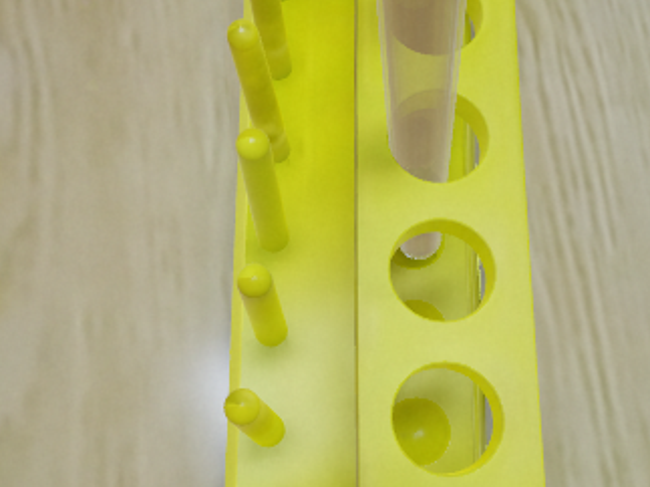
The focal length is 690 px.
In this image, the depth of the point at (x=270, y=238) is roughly 218 millimetres.
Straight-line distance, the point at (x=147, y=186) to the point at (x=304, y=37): 78 millimetres.
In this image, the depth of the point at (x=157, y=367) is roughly 230 millimetres.
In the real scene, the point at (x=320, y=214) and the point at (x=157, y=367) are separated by 76 millimetres, point to point.
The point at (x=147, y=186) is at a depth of 250 millimetres.
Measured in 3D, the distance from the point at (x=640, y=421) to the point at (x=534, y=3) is 161 millimetres.
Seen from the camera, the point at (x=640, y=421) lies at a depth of 224 millimetres.
